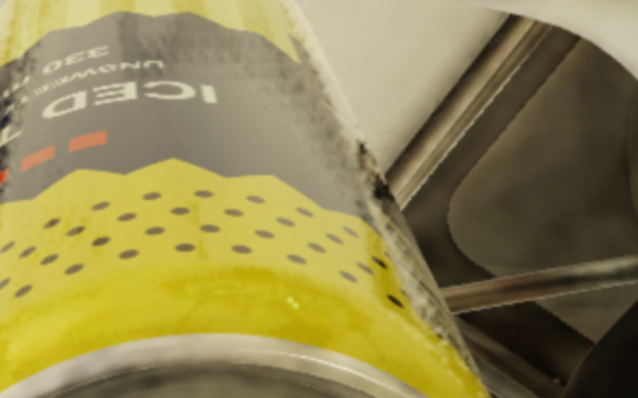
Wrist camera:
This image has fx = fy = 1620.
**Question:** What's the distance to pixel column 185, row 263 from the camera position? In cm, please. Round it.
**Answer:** Estimated at 12cm.

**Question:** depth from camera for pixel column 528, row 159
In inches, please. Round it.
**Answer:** About 19in from the camera.

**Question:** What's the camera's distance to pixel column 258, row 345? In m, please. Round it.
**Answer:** Approximately 0.11m.

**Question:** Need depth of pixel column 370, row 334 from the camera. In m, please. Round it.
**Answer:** Roughly 0.12m.

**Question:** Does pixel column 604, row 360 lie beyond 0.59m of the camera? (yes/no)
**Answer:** No.

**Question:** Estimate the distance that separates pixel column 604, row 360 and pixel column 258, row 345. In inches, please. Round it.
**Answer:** Roughly 9in.

